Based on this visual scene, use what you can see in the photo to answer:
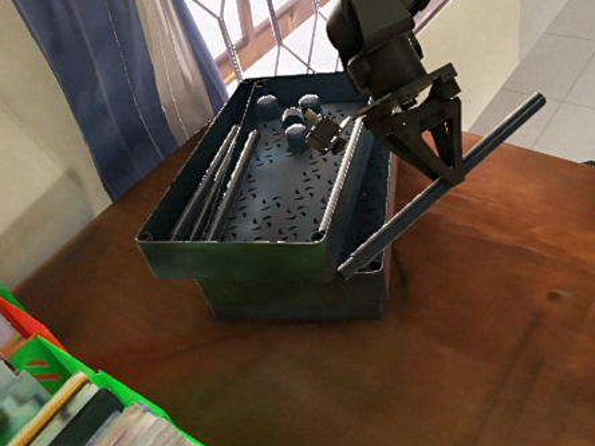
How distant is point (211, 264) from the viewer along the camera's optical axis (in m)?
0.72

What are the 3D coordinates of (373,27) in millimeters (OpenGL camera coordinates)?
(68, 174, -557)

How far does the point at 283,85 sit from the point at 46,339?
0.52 meters

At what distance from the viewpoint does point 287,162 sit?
88.7 centimetres

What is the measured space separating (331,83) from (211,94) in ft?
0.94

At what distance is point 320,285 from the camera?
71.5cm

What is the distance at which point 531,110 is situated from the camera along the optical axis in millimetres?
614

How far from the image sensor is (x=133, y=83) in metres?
1.01

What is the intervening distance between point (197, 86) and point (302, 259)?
54.8cm

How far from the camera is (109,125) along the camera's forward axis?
0.98 m

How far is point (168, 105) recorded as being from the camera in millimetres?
1076

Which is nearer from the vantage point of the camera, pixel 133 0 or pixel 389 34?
pixel 389 34

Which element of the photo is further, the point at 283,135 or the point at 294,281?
the point at 283,135

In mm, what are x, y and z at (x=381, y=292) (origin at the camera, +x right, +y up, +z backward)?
(95, -78, -710)

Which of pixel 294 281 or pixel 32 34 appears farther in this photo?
pixel 32 34

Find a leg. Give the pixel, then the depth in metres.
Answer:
[381, 240], 0.571 metres

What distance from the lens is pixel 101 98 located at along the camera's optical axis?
93.5 cm

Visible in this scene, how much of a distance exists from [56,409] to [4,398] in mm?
48
